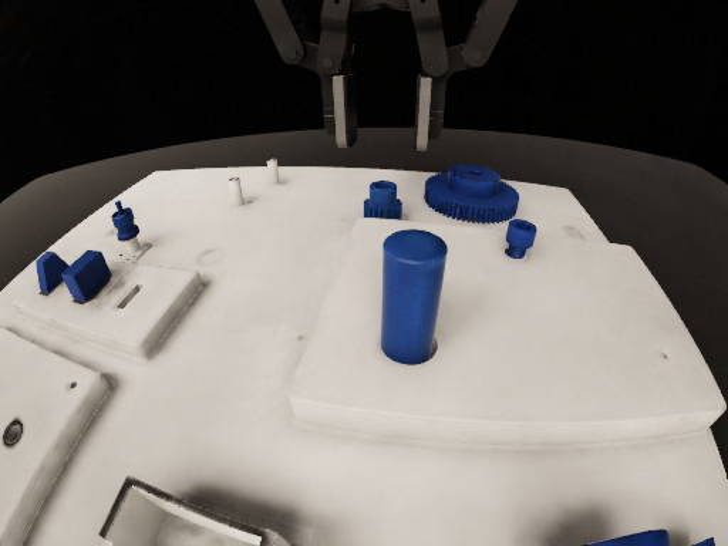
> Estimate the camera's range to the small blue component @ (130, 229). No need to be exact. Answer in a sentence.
The image puts the small blue component @ (130, 229) at a depth of 17 centimeters.
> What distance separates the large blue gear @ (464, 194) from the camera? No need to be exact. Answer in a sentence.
The large blue gear @ (464, 194) appears at a camera distance of 20 centimeters.
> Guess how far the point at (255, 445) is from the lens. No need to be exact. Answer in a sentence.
The estimated depth of the point at (255, 445) from the camera is 9 centimeters.
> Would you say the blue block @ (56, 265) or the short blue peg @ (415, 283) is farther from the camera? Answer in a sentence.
Between the blue block @ (56, 265) and the short blue peg @ (415, 283), the object deeper in the scene is the blue block.
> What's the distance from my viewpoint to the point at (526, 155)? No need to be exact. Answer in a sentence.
Along the camera's viewing axis, the point at (526, 155) is 34 centimeters out.
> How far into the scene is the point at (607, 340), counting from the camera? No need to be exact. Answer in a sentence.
The point at (607, 340) appears at a camera distance of 10 centimeters.
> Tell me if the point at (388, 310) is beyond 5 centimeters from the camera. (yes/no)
Yes
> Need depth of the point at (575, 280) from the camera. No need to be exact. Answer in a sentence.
The image puts the point at (575, 280) at a depth of 13 centimeters.
